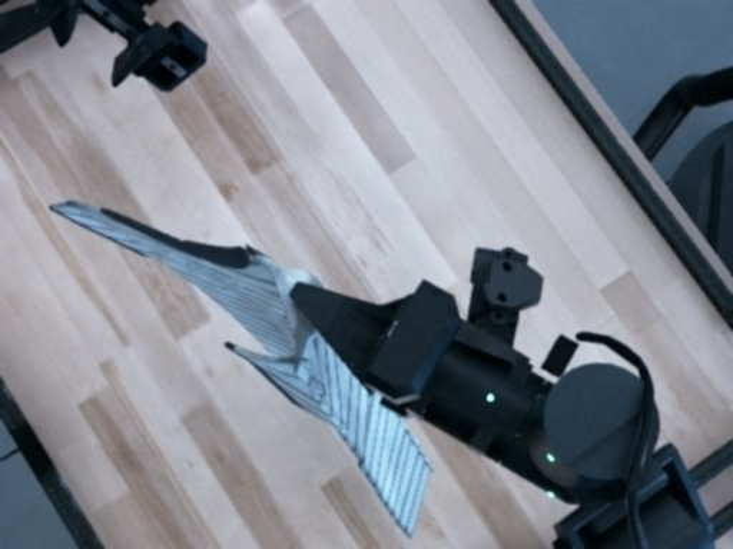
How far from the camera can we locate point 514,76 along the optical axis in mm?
1267

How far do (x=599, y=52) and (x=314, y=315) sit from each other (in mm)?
1622

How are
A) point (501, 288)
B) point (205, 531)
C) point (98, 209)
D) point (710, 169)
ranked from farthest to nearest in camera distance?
1. point (710, 169)
2. point (205, 531)
3. point (98, 209)
4. point (501, 288)

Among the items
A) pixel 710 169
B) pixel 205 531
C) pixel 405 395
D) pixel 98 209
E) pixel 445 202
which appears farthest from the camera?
pixel 710 169

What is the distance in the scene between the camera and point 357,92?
4.122ft

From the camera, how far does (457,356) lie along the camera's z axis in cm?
59.3

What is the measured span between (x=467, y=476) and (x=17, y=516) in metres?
1.035

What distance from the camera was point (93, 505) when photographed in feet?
3.769

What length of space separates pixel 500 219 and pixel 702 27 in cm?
110.3

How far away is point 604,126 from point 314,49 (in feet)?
1.181

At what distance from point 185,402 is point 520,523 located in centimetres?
39.8

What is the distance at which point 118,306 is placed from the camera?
47.02 inches

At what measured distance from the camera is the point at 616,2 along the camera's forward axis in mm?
2108

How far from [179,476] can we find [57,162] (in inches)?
15.53

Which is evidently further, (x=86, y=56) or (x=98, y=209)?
(x=86, y=56)

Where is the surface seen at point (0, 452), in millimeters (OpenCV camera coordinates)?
(-661, 322, 1889)

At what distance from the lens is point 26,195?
121.7 centimetres

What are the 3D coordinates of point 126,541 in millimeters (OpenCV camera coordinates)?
(-262, 292, 1142)

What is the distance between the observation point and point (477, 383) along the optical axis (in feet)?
1.925

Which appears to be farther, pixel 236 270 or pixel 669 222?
pixel 669 222

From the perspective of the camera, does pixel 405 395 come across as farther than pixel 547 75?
No

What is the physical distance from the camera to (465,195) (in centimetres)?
123.5

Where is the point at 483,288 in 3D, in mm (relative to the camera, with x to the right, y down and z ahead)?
(67, 8, 602)
